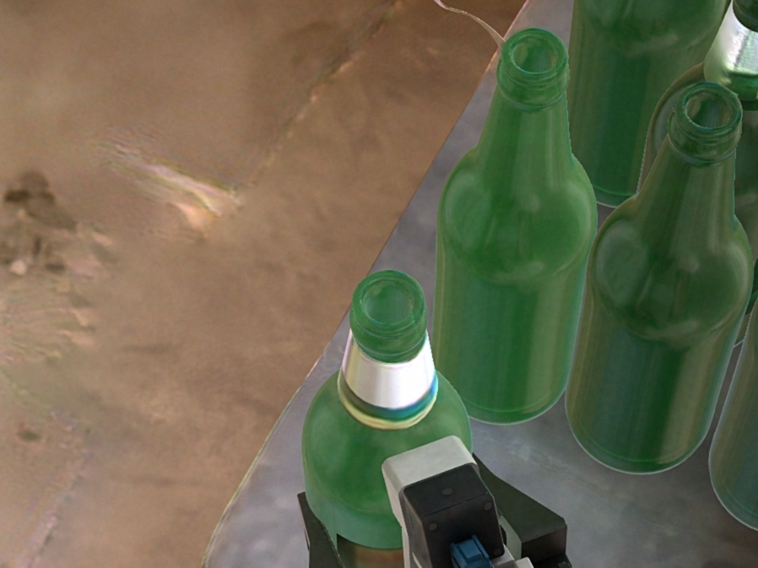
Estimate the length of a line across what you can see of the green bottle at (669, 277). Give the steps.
True size ≈ 7.0 cm
Edge pixels: (588, 257), (749, 297)
Apparent size = sqrt((749 - 588)^2 + (297 - 257)^2) = 166 px
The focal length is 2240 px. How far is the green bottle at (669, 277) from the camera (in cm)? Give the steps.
Depth = focal length * true size / apparent size = 2240 * 7.0 / 166 = 94.5 cm
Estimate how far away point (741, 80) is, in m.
0.926
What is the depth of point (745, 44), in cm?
90.9
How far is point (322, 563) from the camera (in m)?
0.918
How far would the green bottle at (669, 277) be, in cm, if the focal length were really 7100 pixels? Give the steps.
Depth = focal length * true size / apparent size = 7100 * 7.0 / 166 = 299.4 cm
